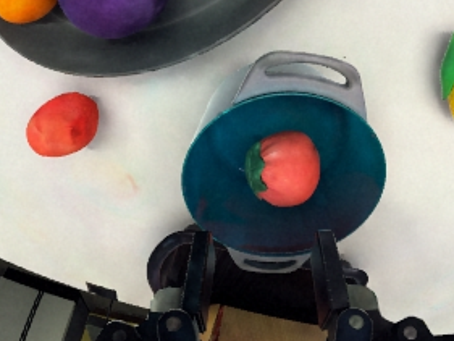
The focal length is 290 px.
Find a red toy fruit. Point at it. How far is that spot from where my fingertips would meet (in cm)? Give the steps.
Where the fingertips would meet: at (263, 241), depth ≈ 12.6 cm
Red toy fruit: at (294, 162), depth ≈ 18.6 cm
Ahead = object depth - fingertip depth = 18.6 - 12.6 = 6.0 cm
Right of the fingertips ≈ 2.2 cm
Down from the fingertips ≈ -4.1 cm
Distance = sqrt(ahead^2 + right^2 + down^2) = sqrt(6.0^2 + 2.2^2 + (-4.1)^2) = 7.6 cm
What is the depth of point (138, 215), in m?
0.280
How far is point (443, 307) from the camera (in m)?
0.453
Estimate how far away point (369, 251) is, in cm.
32.1
